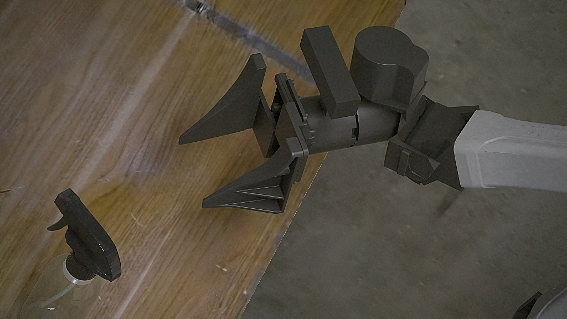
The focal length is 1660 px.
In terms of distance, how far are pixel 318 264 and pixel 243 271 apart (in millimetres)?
773

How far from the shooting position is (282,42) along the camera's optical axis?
6.563 feet

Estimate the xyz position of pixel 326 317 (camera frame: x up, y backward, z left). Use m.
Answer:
(-0.251, -2.629, -0.068)

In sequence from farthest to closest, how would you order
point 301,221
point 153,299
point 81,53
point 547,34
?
point 301,221
point 547,34
point 81,53
point 153,299

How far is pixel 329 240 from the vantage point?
2508mm

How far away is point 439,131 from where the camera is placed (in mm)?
1603

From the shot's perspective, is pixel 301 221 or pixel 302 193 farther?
pixel 301 221

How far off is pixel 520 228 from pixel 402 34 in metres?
0.809

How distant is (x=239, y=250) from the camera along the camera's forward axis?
70.89 inches

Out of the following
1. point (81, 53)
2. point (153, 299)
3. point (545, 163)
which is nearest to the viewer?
point (545, 163)

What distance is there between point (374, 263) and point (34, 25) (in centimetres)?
82.7

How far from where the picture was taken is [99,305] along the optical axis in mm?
1691

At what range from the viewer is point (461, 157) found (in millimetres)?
1580

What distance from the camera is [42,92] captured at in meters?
1.814

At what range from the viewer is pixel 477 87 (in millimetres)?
2207

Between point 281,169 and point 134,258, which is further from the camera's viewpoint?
point 134,258

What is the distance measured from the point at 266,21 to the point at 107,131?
290mm

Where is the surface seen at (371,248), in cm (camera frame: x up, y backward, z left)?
(-13.4, -248.6, -13.2)

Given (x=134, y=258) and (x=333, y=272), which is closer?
(x=134, y=258)

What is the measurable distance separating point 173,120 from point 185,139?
22.2cm

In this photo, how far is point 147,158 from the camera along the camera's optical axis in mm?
1821

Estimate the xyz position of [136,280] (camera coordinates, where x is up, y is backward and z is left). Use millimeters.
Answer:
(-126, -1726, 153)

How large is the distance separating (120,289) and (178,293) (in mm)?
64
